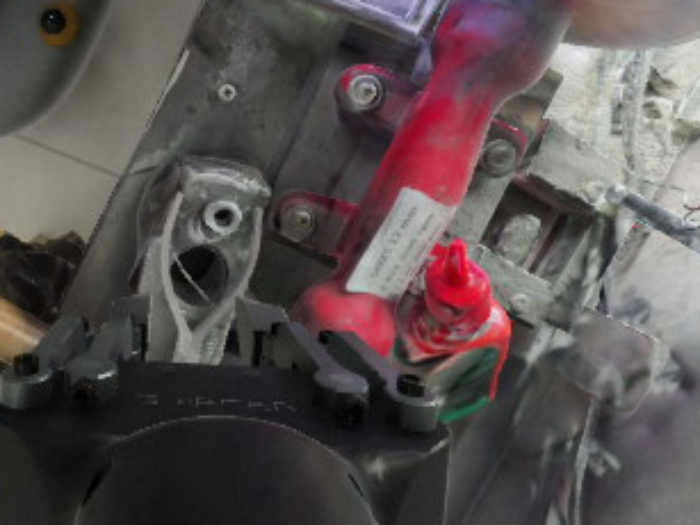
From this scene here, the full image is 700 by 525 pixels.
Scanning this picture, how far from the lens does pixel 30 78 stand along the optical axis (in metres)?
0.780

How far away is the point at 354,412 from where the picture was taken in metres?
0.126

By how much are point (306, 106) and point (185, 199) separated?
0.085m

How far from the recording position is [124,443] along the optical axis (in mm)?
91

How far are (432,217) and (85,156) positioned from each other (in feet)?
3.245

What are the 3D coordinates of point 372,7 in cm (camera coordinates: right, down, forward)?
(1.0, -11.9, 27.4)

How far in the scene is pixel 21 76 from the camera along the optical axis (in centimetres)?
77.1

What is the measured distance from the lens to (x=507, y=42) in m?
0.267

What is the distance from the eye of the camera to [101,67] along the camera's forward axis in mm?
1045

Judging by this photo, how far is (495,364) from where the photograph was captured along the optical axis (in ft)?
1.146

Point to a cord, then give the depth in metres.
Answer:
[578, 482], 0.354 metres

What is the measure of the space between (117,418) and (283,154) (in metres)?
0.221

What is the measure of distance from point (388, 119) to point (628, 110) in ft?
0.426

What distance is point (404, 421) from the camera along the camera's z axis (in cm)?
12.7

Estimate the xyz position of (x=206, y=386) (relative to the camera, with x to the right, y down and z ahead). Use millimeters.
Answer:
(-32, 27, 131)
